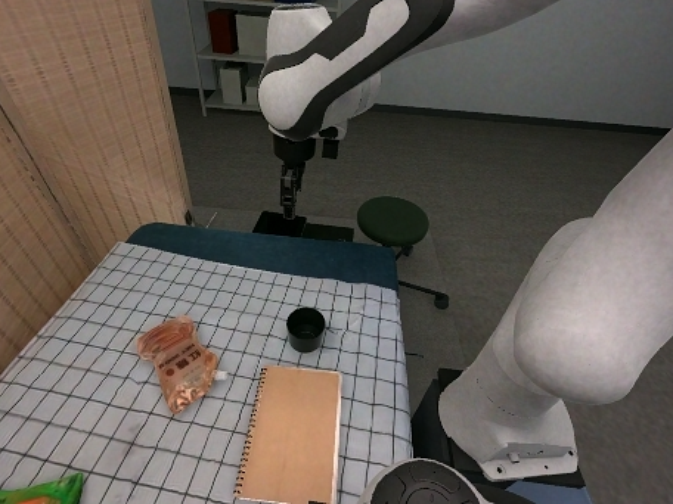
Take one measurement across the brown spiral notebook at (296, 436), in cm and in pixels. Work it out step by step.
Actual span ~ 15.0 cm
Edges: (248, 432), (339, 440)
Span in the image = sqrt((339 - 248)**2 + (440 - 432)**2) = 91 px
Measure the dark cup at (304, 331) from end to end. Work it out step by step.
Actual span ~ 8.6 cm
Edges: (300, 351), (309, 308)
Span in the image = sqrt((309 - 300)**2 + (351 - 308)**2) = 44 px
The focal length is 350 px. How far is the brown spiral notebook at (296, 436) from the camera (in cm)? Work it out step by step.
Distance from the camera = focal length * actual span / span in the image = 350 * 15.0 / 91 = 57.7 cm
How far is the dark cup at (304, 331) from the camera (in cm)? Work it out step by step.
Distance from the camera = focal length * actual span / span in the image = 350 * 8.6 / 44 = 68.4 cm
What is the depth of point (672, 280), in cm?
28.1
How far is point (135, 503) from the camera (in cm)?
50.2
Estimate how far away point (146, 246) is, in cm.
89.6
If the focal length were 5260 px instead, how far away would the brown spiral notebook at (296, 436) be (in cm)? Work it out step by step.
Distance from the camera = focal length * actual span / span in the image = 5260 * 15.0 / 91 = 867.0 cm
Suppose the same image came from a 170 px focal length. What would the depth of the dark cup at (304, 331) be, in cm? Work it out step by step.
Distance from the camera = focal length * actual span / span in the image = 170 * 8.6 / 44 = 33.2 cm
